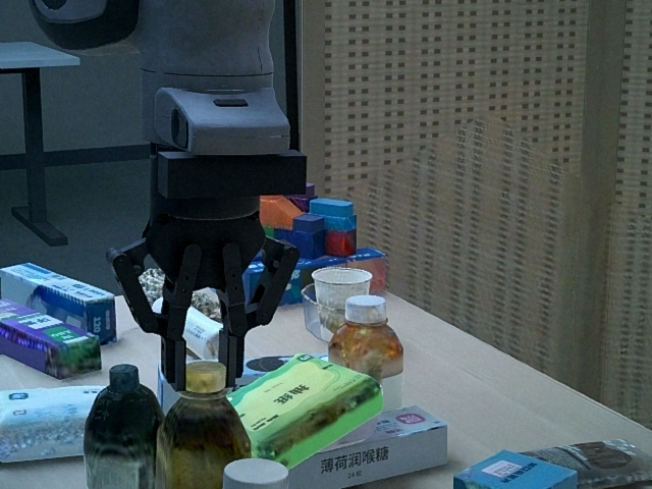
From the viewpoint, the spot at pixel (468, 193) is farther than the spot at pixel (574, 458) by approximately 3.0 ft.
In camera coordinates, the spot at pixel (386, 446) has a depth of 4.0 ft.
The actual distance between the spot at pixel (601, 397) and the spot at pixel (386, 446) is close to 3.9 ft.
